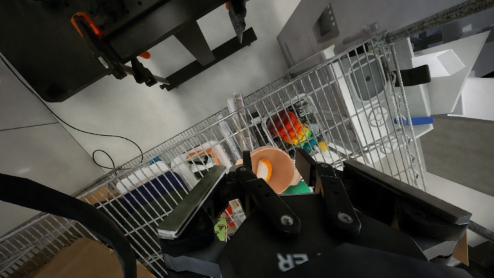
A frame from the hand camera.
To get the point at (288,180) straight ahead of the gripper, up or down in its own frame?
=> It's down in the gripper's frame.
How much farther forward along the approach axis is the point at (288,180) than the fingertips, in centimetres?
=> 16.7 centimetres more.
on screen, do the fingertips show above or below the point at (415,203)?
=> The fingertips appear above the point at (415,203) in the photo.
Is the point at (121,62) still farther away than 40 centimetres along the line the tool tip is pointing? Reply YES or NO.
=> NO
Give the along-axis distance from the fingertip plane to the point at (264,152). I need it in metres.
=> Something like 0.210 metres.
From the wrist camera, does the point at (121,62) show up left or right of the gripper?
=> Should be left.
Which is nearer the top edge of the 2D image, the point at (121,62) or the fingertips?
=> The point at (121,62) is nearer the top of the 2D image than the fingertips.
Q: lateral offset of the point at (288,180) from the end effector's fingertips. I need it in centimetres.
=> Estimate: 7.7 centimetres to the right.
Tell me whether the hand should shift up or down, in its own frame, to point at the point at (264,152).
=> Shift down.
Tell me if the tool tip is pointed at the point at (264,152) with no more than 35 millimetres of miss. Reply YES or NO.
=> NO
